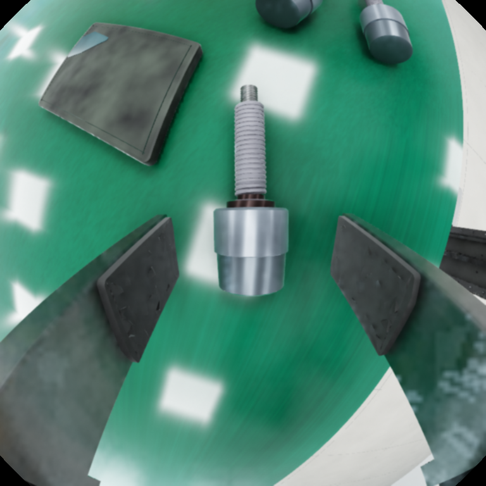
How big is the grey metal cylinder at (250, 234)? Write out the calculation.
Actual span ≈ 4.0 cm
Edge pixels: (250, 194), (250, 295)
Apparent span = 295 − 194 = 101 px
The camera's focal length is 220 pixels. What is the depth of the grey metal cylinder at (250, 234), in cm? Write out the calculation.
Depth = focal length × actual span ÷ apparent span = 220 × 4.0 ÷ 101 = 8.7 cm
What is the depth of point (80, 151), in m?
0.107
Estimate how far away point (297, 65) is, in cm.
9.8
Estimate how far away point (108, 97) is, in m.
0.092
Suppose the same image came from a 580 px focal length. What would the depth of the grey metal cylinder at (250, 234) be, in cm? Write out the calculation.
Depth = focal length × actual span ÷ apparent span = 580 × 4.0 ÷ 101 = 23.0 cm
